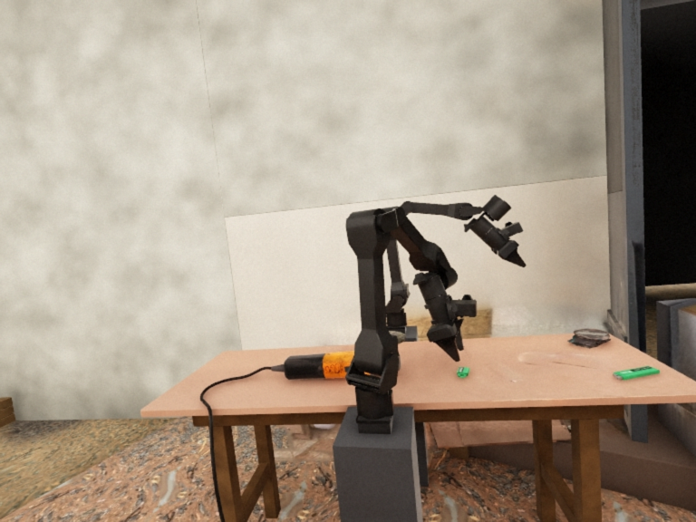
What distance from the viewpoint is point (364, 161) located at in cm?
164.8

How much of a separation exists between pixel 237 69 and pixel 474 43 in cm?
110.3

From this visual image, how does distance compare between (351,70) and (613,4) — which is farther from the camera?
(351,70)

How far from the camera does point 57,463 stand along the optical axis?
1.624 metres

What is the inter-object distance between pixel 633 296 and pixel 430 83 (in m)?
1.158

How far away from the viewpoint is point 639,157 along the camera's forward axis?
104.2 cm

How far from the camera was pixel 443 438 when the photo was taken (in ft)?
4.027

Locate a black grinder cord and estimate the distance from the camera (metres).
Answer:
[201, 399], 0.829 metres

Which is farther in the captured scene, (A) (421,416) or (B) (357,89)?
(B) (357,89)

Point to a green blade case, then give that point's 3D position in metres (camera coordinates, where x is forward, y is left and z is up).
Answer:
[639,372], at (0.757, -0.635, -0.242)

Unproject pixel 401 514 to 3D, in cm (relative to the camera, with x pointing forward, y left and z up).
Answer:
(61.2, -9.3, -44.7)

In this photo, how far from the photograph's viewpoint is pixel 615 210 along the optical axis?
1343 mm

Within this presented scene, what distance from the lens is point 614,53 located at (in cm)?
123.2

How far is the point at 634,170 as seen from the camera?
3.449 feet

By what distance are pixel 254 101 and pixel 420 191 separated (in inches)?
36.05

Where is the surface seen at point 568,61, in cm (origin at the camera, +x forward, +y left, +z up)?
(148.4, -94.4, 85.4)

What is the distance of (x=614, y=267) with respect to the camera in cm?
141.6

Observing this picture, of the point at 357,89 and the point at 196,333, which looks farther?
the point at 196,333

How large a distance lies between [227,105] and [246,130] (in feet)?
0.513
